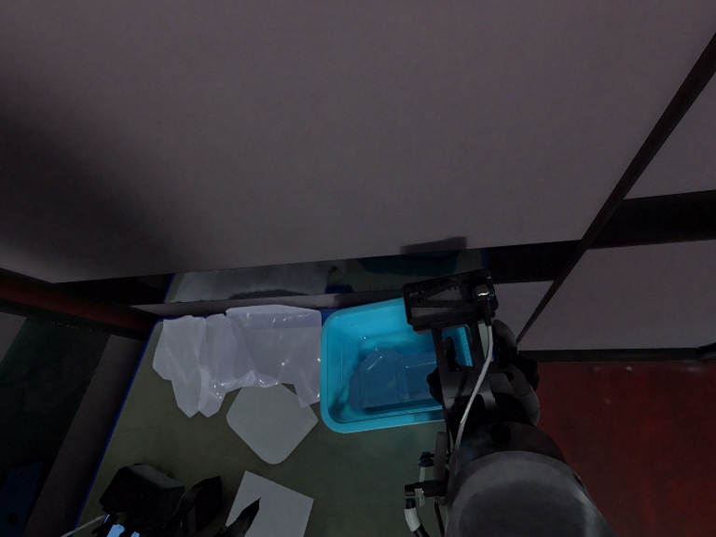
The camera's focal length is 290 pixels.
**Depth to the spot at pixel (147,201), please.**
Approximately 28.8 cm.

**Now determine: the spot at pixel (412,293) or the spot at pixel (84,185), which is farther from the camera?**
The spot at pixel (84,185).

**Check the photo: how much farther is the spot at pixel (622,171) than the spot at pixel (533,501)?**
Approximately 3.3 cm.

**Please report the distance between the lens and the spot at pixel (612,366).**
Approximately 86.9 cm.

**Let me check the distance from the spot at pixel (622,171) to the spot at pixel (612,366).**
Approximately 108.1 cm.

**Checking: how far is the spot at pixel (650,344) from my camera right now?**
Approximately 78.4 cm.

